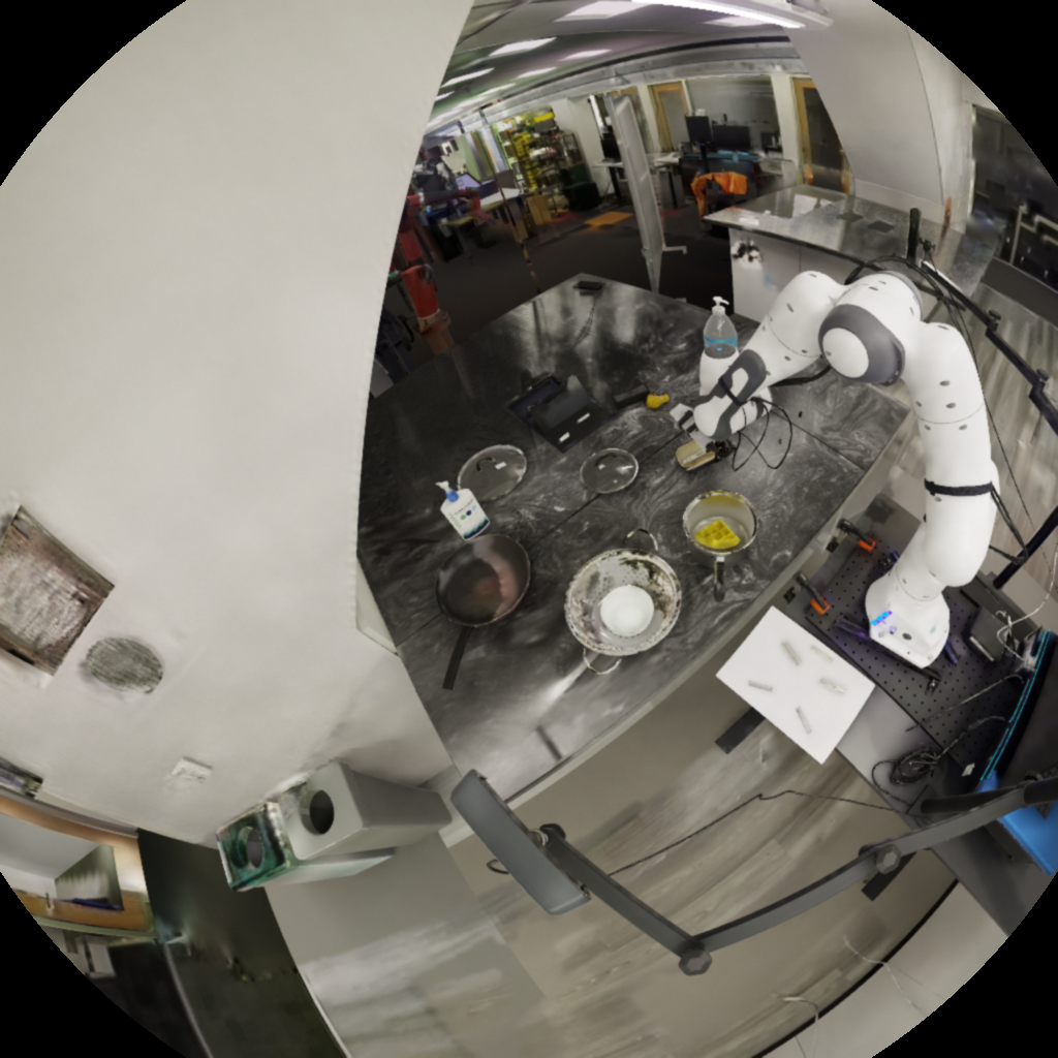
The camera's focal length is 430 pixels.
[request] Could you tell me the width of the glass lid at (611, 462) (inches)? Round it.
[reply] 7
[request] Which is at less depth: the white board at (838, 714) or the steel pot at (741, 508)?
[reply] white board
